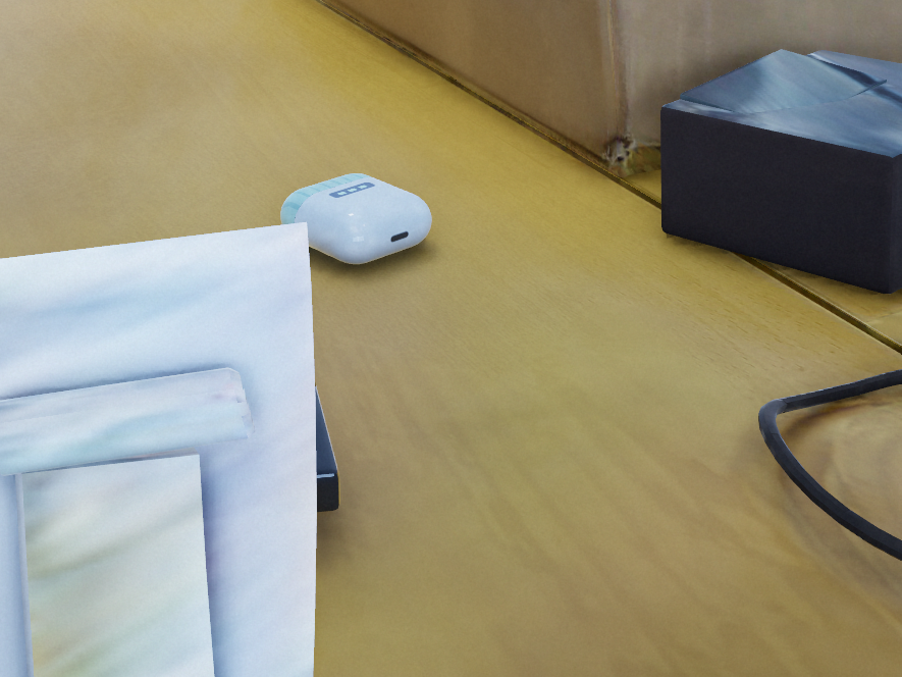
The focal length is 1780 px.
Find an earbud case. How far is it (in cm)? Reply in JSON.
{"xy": [395, 221], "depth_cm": 62.6}
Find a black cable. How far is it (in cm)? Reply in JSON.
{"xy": [777, 405], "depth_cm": 49.1}
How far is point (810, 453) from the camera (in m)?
0.491
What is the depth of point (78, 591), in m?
0.254
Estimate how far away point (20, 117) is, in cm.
80.9
